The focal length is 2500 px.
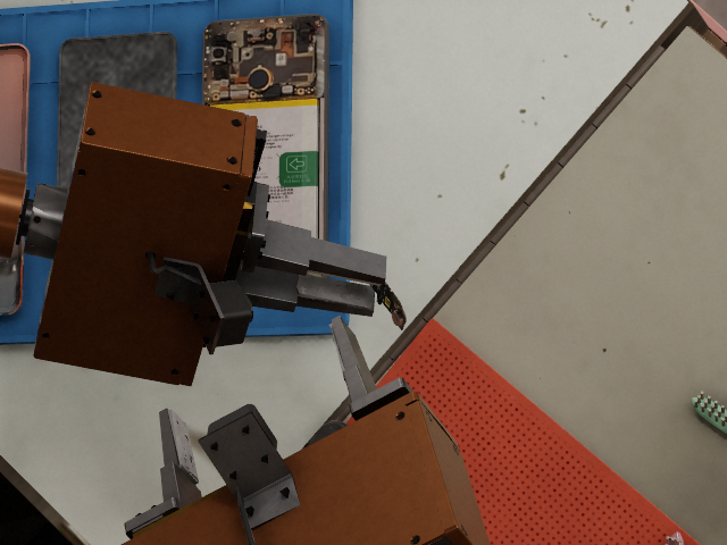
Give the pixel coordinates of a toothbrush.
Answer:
(718, 420)

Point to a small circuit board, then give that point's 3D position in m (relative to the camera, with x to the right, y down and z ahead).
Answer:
[398,310], at (0.017, 0.019, 1.250)

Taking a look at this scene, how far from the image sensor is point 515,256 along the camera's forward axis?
1.367 meters

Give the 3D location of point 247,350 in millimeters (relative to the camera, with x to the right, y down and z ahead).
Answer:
(-65, 44, 1405)

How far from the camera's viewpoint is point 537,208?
1368 mm

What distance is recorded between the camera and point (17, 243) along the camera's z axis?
1.235 metres

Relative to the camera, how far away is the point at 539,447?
52.94 inches

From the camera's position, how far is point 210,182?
3.895 ft

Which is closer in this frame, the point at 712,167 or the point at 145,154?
the point at 145,154

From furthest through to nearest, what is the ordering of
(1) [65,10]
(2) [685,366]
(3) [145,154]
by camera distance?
(1) [65,10], (2) [685,366], (3) [145,154]

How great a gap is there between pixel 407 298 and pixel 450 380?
53 millimetres

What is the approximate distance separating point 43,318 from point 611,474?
0.313m

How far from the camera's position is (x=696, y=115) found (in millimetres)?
1349

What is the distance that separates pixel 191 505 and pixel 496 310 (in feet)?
0.984

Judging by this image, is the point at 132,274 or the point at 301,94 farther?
the point at 301,94

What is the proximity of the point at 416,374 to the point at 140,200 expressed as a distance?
0.781 ft

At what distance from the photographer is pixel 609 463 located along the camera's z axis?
1.334 meters

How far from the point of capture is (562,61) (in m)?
1.376

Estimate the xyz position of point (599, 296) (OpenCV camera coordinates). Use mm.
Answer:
(127, 13, 1350)
